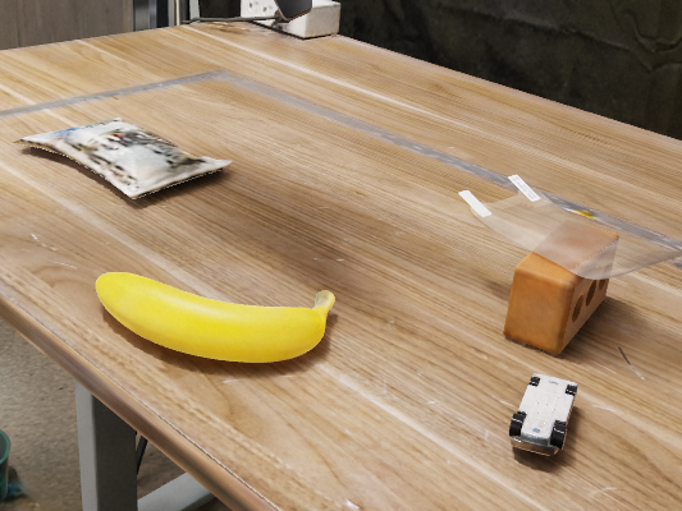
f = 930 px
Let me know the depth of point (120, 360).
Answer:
57.5 cm
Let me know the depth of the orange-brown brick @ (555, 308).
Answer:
60.4 cm
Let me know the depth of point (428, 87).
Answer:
114.9 cm
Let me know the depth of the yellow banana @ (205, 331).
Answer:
56.1 cm
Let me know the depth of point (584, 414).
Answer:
56.3 cm
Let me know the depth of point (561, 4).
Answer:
114.1 cm
